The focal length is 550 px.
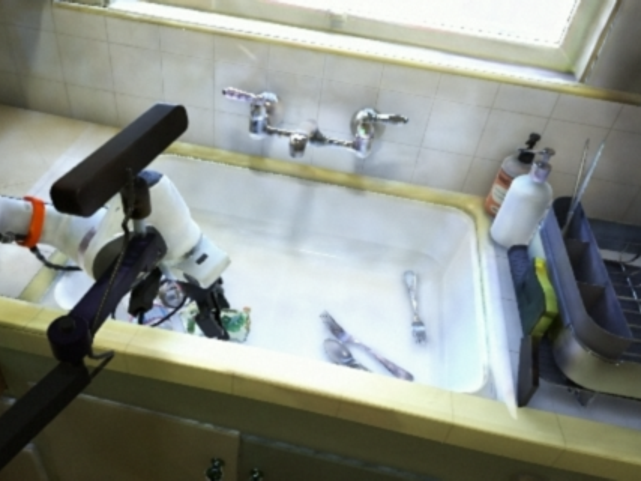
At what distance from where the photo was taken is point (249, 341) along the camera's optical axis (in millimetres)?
1055

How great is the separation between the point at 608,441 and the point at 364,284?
55.3cm

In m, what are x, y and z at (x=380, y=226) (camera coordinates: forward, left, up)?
(1.221, -0.131, 0.031)

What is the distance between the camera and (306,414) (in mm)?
852

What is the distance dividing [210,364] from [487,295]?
1.637ft

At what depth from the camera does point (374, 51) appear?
3.388 feet

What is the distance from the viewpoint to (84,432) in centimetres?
98.9

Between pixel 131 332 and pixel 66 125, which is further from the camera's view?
pixel 66 125

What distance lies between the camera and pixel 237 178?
1216mm

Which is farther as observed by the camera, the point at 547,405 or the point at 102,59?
the point at 102,59

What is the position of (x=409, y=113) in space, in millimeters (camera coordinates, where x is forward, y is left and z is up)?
(1095, -173, 248)

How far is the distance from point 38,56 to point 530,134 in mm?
997

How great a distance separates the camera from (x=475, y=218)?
1.170 m

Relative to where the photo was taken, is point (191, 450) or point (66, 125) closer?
point (191, 450)

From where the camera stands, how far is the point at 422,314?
3.805 feet

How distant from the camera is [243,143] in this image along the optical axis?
119.5cm

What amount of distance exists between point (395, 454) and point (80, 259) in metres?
0.568
